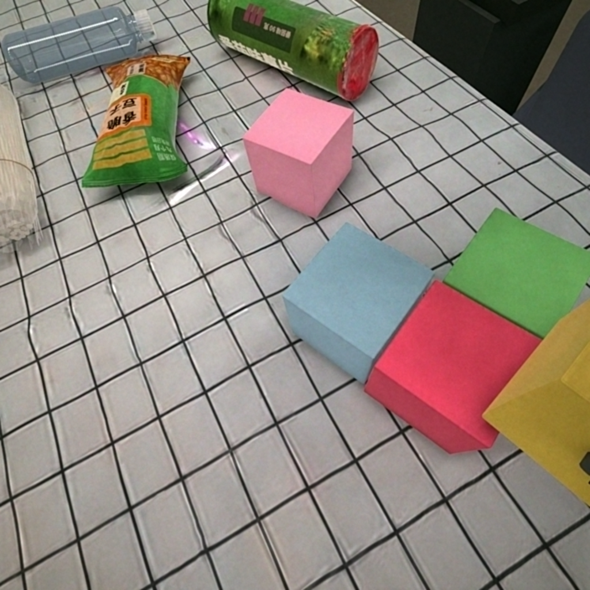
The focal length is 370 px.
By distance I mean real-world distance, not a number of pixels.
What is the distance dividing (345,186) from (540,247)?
0.182 metres

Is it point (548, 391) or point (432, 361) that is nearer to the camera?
point (548, 391)

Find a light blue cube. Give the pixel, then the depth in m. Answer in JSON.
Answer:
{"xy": [332, 312], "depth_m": 0.227}

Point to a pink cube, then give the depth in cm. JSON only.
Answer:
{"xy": [286, 169], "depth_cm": 30.8}

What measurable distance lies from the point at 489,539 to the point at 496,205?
263 millimetres

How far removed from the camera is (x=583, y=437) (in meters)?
0.124

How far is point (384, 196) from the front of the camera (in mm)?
351

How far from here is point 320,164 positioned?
0.299 meters

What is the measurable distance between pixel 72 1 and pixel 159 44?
216mm

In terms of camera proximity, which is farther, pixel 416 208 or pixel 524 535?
pixel 416 208

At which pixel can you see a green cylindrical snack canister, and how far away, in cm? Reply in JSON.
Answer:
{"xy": [268, 30], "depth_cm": 39.8}

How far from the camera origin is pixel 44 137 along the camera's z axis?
1.427ft

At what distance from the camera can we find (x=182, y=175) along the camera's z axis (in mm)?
387

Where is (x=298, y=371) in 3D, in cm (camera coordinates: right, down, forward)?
(0.2, 5.9, 28.2)

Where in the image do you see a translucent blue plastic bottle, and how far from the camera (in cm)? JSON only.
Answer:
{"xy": [90, 48], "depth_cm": 45.3}

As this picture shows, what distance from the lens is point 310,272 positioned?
24.1 cm

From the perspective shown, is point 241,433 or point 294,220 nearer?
point 241,433

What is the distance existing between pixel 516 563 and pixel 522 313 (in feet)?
0.499

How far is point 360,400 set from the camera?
270mm

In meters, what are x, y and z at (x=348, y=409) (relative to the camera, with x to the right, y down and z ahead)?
(0.039, 0.084, 0.268)

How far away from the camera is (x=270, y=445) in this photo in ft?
0.850
